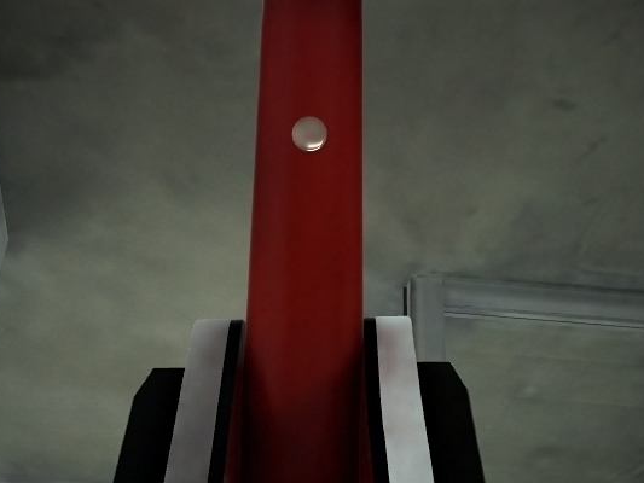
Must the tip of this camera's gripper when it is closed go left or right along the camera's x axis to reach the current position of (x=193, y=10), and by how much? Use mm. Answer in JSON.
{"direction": "left", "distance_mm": 189}

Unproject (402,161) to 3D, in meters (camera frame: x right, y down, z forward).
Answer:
(0.147, -0.146, 1.615)

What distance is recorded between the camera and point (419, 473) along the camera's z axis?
10.2cm

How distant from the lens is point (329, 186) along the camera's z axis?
116 mm

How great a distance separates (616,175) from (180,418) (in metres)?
1.620

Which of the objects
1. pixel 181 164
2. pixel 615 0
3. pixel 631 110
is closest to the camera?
pixel 615 0

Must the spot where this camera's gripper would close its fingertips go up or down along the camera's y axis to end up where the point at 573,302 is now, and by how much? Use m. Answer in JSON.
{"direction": "down", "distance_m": 0.117}

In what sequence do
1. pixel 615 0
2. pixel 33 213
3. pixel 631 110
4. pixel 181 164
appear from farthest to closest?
1. pixel 33 213
2. pixel 181 164
3. pixel 631 110
4. pixel 615 0

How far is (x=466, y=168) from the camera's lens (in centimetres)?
162.5

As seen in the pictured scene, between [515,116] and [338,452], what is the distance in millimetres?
1441

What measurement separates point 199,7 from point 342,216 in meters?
1.274

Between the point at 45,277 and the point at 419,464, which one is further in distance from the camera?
the point at 45,277

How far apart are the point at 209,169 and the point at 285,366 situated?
1.563m

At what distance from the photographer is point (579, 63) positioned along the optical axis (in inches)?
54.80

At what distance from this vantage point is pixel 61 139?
5.259 ft

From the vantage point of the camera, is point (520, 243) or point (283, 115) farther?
point (520, 243)

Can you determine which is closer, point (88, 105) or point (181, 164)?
point (88, 105)

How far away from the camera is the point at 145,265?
1.956 meters

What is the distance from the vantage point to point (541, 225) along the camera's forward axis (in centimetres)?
176.7

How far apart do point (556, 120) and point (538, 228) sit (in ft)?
1.080

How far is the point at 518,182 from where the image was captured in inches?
65.15

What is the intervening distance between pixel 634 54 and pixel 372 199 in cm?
55.8

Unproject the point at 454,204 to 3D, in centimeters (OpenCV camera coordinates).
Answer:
(25.7, -7.1, 172.1)

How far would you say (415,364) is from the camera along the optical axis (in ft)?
0.379

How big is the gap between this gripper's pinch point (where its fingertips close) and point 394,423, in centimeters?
2.6

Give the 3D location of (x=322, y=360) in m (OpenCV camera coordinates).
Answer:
(0.000, 0.016, 0.117)

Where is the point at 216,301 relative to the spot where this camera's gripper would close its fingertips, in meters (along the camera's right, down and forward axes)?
(-0.242, 0.123, 1.949)
